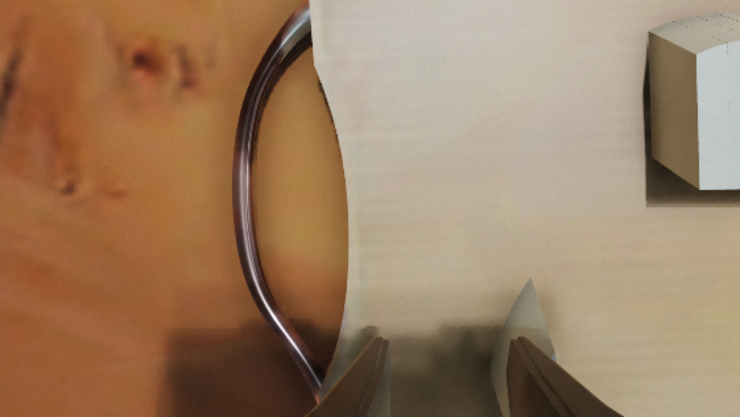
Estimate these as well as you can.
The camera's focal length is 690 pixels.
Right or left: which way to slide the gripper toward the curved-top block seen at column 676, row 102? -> right
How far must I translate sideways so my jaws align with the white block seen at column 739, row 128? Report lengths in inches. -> right 2.5 inches
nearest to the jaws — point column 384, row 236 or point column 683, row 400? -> point column 384, row 236
